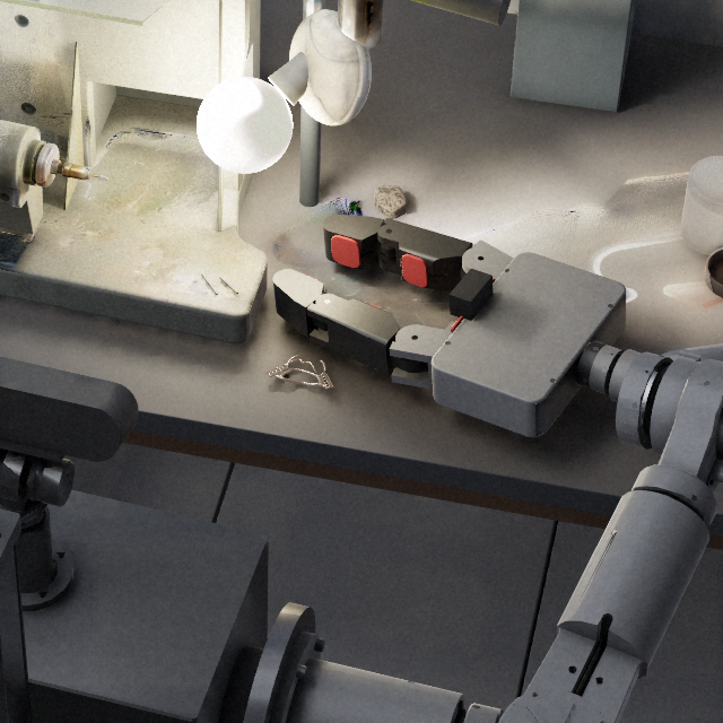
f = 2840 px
Input: What distance separates the speckled stone at (395, 205) from the camera? Reply in plain English.
Output: Somewhere near 2.74 m.
Input: Say whether the surface at (393, 555) is located less than 2 m from the camera that shot this.
Output: no
Input: Is the surface at (166, 67) more remote from the camera than the surface at (624, 654)?
Output: yes
Input: I'd like the distance from the camera to the surface at (186, 228). Reply in plain English.
Output: It's roughly 2.67 m from the lens.
